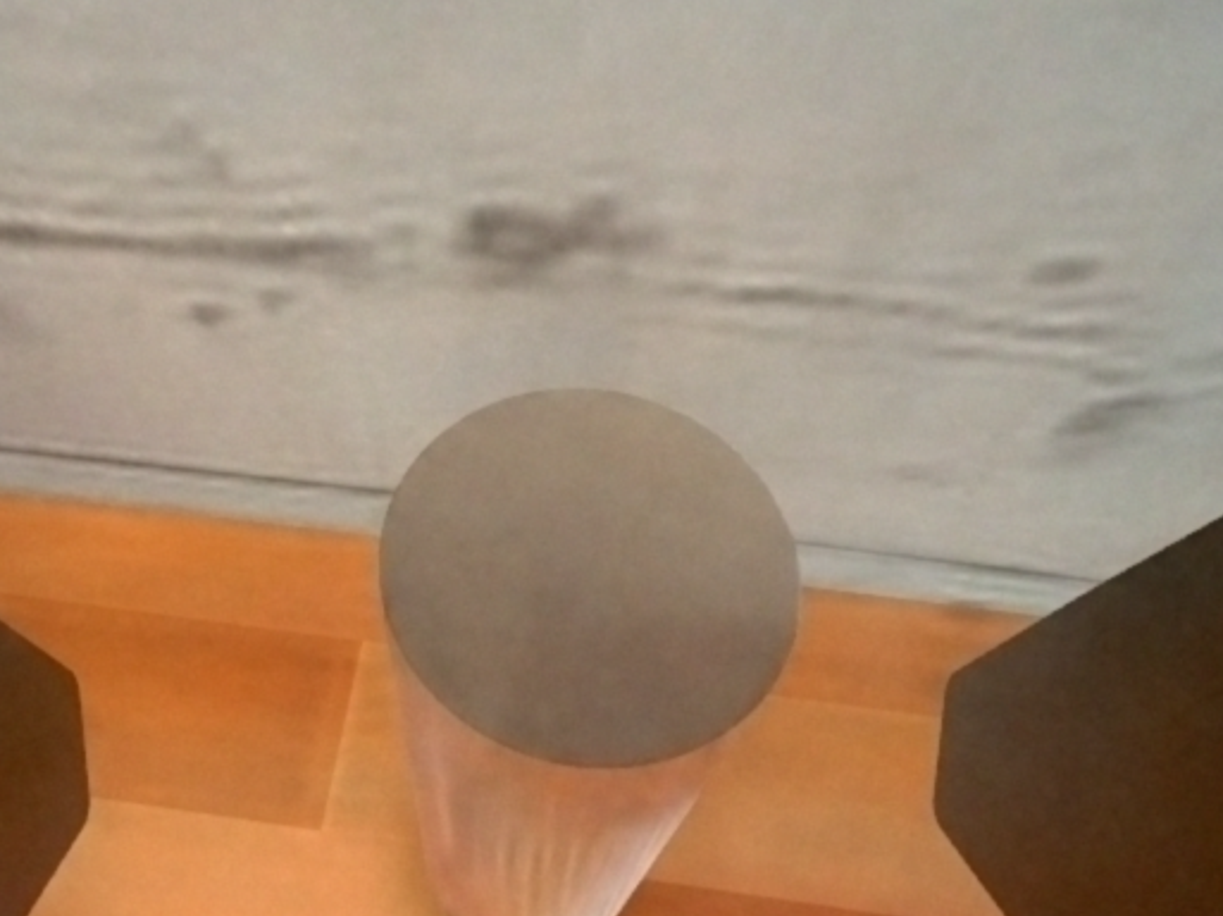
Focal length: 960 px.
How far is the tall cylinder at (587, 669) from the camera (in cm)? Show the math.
Actual span: about 2.8 cm
Endpoints: (398, 702), (795, 634)
Apparent span = sqrt((795 - 398)^2 + (702 - 634)^2) = 403 px
Depth = focal length * actual span / apparent span = 960 * 2.8 / 403 = 6.7 cm
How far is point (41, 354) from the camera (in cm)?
14.0
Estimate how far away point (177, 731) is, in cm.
15.0
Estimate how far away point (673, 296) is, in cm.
11.4
